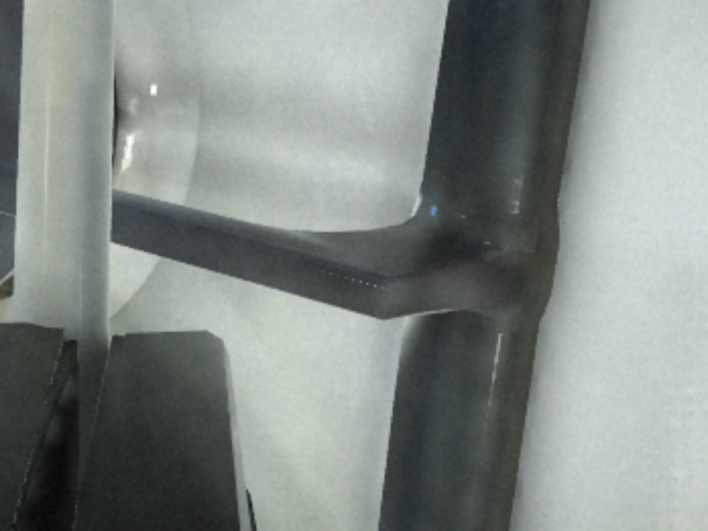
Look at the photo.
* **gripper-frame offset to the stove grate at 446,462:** 45mm to the right, 52mm down, 136mm forward
